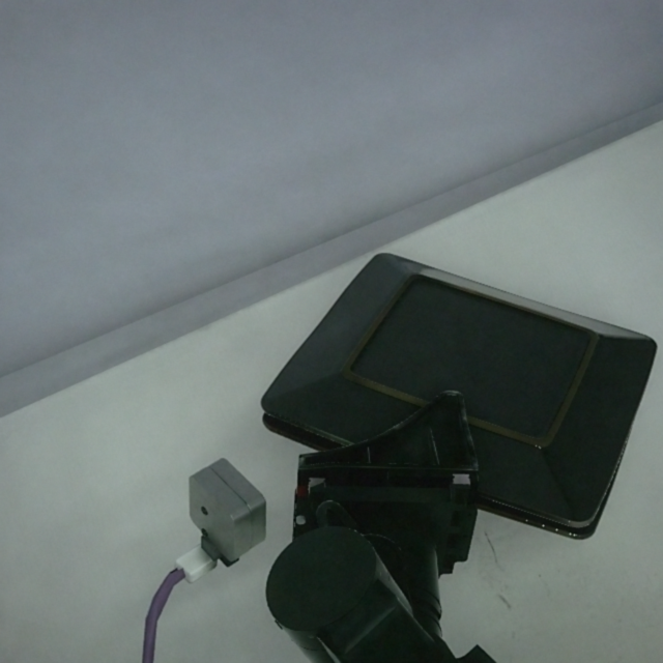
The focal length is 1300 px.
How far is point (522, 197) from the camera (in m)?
1.02
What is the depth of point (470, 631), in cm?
89.6
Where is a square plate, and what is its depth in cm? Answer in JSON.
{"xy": [354, 373], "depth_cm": 81.1}
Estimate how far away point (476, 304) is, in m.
0.89
